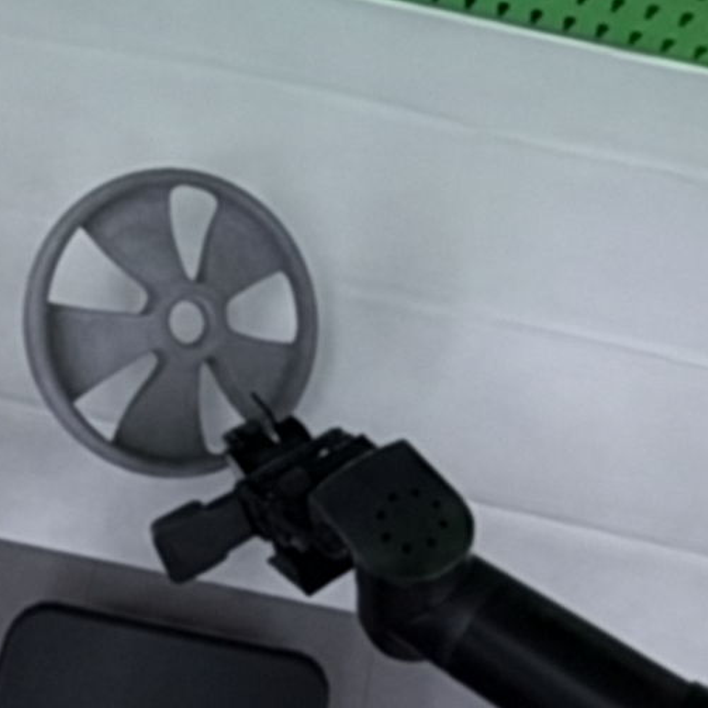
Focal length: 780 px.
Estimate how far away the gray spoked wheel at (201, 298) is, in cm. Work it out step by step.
Physical size: about 29.2 cm
Endpoints: (46, 406), (292, 237)
Size in pixels = sqrt((292 - 46)^2 + (406 - 237)^2) = 298 px
Distance from the camera = focal length * physical size / size in pixels = 780 * 29.2 / 298 = 76.4 cm
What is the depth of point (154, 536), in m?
0.586
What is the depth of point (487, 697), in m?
0.471
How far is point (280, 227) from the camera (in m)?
0.786
